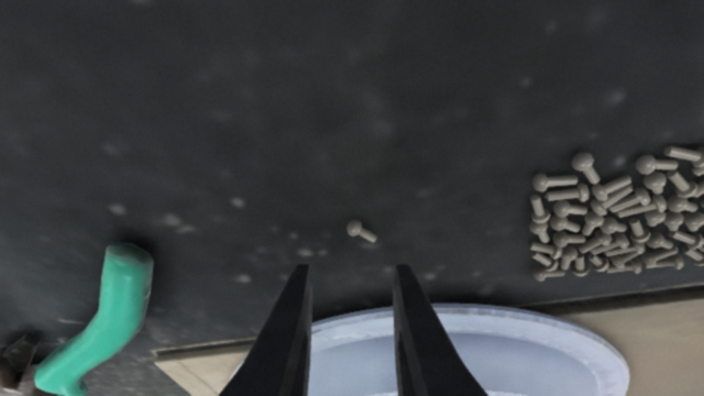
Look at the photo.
Operator: Determine the left-right offset of the small metal fastener at <565, 208> from the fingertips. (Unit: metres) Leave out the unit. Use signs: + is right.
Robot: 0.054
Operator: L/R offset to the point at <250, 321> from the tips (metres)? Leave out the unit. Positive means right.
Robot: -0.038
Operator: How far in the gripper's pointing direction does the small screw at <352, 227> lie beyond the fingertips (metres)? Leave out the unit.
Robot: 0.013
Operator: How far do I shift left or right to line up with the point at <365, 249> (metres)? Leave out the unit. Positive means right.
Robot: 0.004
Operator: How far should I advance the hand so its fingertips are level with the small metal fastener at <565, 208> (metres)? Leave out the unit.
Robot: 0.012
